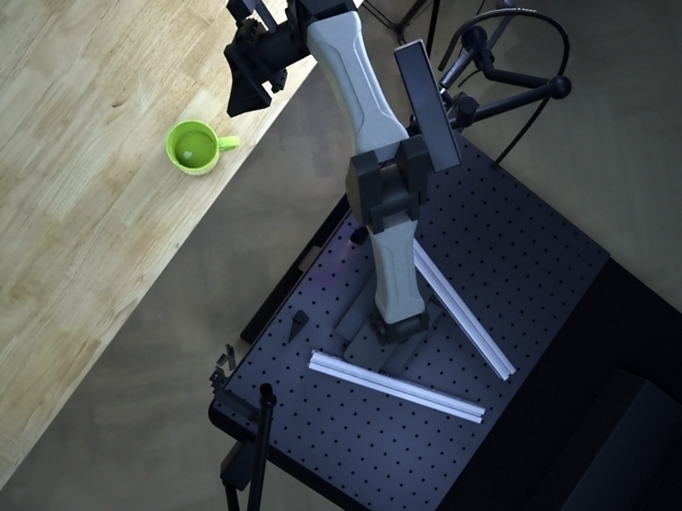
Along the camera's viewing axis, the green mug at 185,146 is 1.13 metres out.
Along the camera's viewing axis, pixel 422,348 is 1.16 metres out.
Along the camera's viewing axis, pixel 35,340 is 1.12 metres out.
Along the camera's viewing axis, pixel 675,354 is 1.25 metres out.
Along the camera's viewing axis, pixel 557,202 is 2.01 metres out.
Along the camera's viewing axis, pixel 584,120 is 2.01 metres out.
